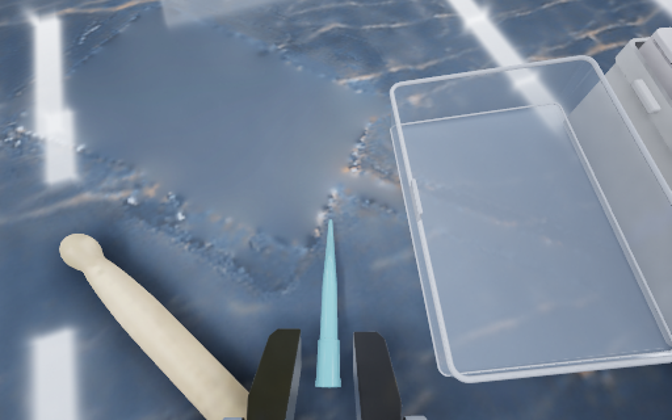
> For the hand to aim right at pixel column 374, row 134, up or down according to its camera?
Up.
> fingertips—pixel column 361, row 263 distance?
About 4.0 centimetres.
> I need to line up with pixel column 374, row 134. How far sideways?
2.4 centimetres right.
